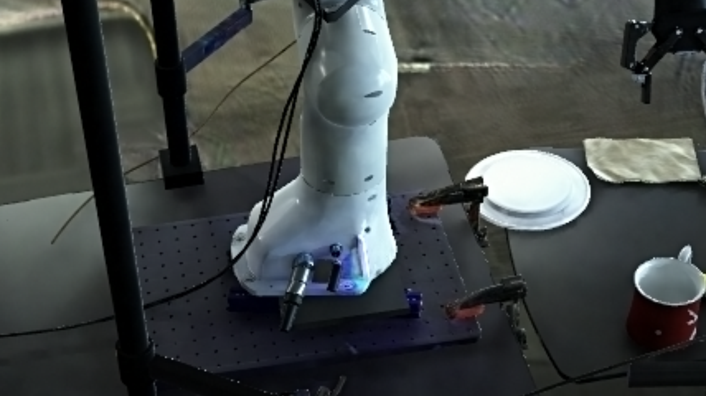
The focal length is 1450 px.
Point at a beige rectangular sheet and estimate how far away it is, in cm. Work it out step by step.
Position in the image: (678, 155)
Edge pixels: (587, 160), (697, 160)
Size in the image = 697 − 587 = 110 px
Real size ≈ 16.8 cm
Depth = focal length × real size ÷ size in the image = 1450 × 16.8 ÷ 110 = 221.5 cm
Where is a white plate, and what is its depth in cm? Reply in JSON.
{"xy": [536, 175], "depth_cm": 227.4}
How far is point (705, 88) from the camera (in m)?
2.54
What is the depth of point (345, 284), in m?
1.92
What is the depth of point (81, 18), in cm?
132.2
